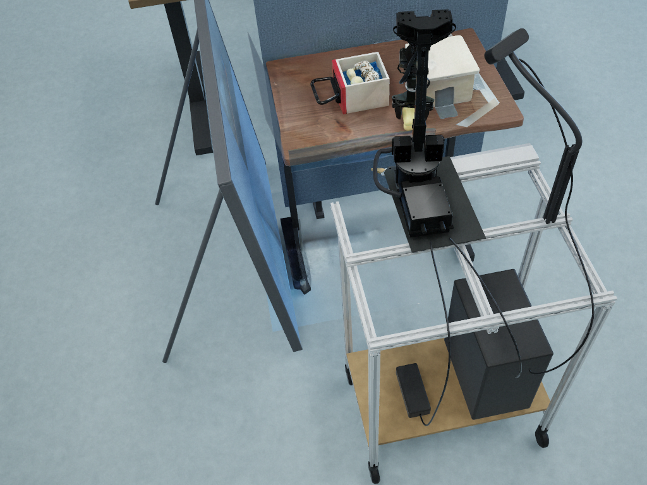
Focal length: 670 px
Question: Depth ordering question: the point at (184, 52) in front of the drawer at (348, 100) relative to the camera? (Y/N)
Answer: N.

Question: Of the point at (288, 180) and the point at (357, 30), which one is farther from the camera?
Answer: The point at (288, 180).

Question: Compute the norm of the vector from the drawer at (348, 100) to the point at (357, 30).
Answer: 0.9ft.

